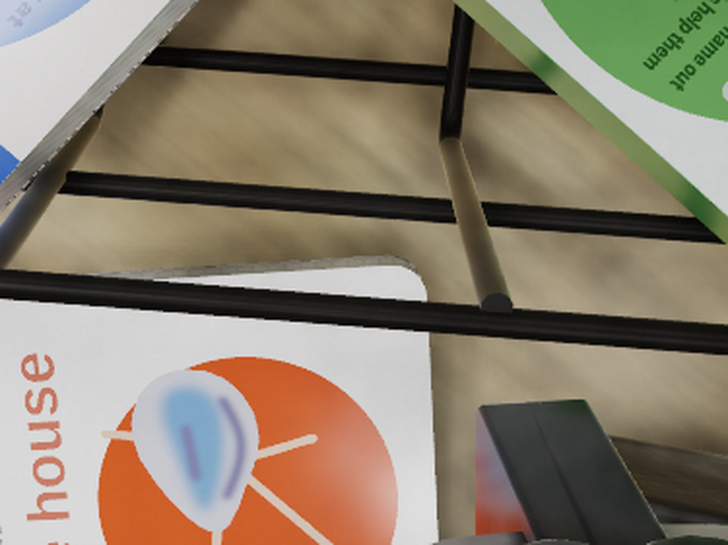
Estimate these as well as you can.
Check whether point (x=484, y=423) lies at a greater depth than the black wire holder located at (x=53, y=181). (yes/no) no
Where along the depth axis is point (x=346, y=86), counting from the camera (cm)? 30.4 cm
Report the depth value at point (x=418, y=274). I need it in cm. 31.1 cm
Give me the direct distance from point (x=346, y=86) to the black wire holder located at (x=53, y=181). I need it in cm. 7.7 cm
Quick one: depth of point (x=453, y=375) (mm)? 317 mm
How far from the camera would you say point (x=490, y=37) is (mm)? 303 mm
